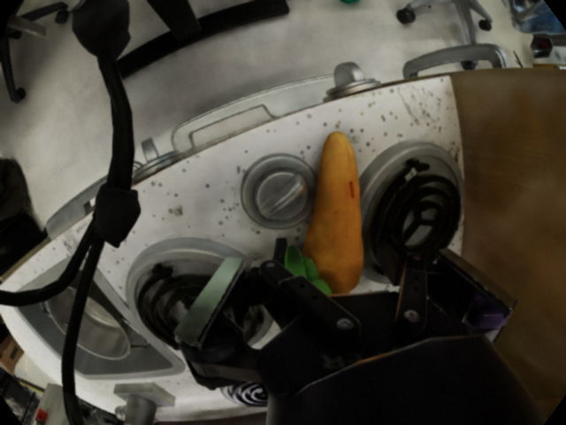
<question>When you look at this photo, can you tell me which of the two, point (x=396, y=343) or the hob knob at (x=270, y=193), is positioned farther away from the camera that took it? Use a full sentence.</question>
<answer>From the camera's viewpoint, the farther of point (x=396, y=343) and the hob knob at (x=270, y=193) is the hob knob at (x=270, y=193).</answer>
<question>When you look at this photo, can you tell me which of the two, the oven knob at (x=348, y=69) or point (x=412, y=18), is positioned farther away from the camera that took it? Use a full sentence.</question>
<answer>From the camera's viewpoint, the farther of the oven knob at (x=348, y=69) and point (x=412, y=18) is point (x=412, y=18).</answer>
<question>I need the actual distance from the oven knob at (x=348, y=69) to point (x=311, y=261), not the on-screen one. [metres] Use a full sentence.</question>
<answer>The distance from the oven knob at (x=348, y=69) to point (x=311, y=261) is 0.159 metres.</answer>
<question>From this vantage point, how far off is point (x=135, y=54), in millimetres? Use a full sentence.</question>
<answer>The camera sees point (x=135, y=54) at a depth of 481 millimetres.</answer>
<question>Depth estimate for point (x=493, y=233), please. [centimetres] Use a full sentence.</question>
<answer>Looking through the camera, point (x=493, y=233) is about 15.8 centimetres away.</answer>
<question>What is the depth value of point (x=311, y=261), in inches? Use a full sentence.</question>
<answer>The distance from the camera to point (x=311, y=261) is 5.8 inches.</answer>
